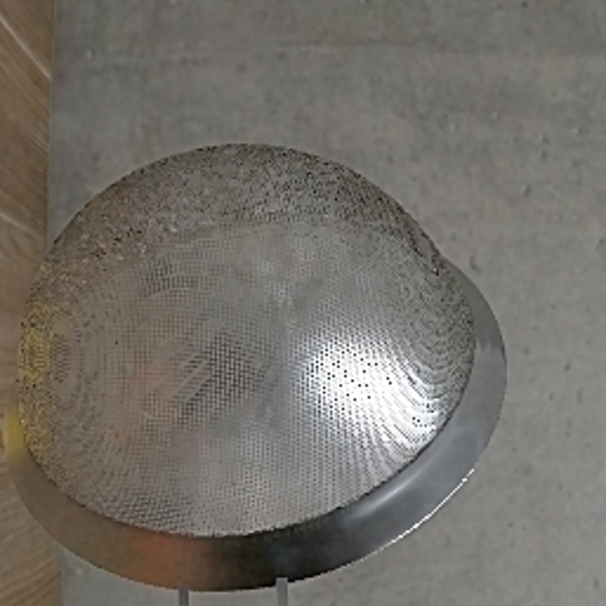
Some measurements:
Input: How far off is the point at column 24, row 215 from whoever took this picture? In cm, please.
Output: roughly 64.8 cm
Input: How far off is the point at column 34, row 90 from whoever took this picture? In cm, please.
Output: roughly 67.5 cm
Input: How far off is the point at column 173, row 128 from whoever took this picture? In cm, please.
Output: roughly 72.9 cm
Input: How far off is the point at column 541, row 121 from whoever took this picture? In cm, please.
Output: roughly 73.7 cm
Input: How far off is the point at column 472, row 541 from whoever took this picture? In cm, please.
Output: roughly 68.8 cm
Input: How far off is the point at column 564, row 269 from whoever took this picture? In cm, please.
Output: roughly 71.9 cm
